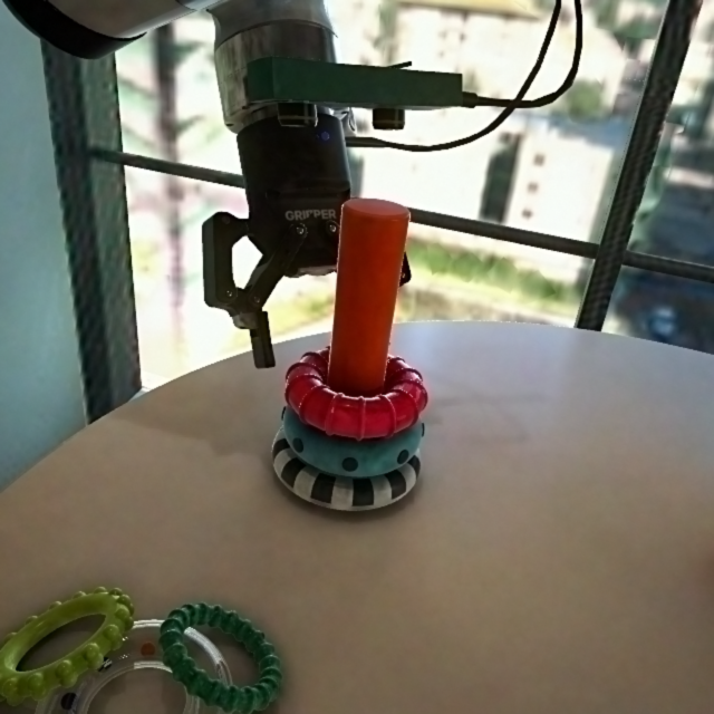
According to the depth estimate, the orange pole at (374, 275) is 37 cm from the camera.
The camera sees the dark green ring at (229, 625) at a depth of 32 cm.
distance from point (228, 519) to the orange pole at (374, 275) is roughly 18 cm
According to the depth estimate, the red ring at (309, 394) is 40 cm from the camera.
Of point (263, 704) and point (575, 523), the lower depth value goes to point (263, 704).
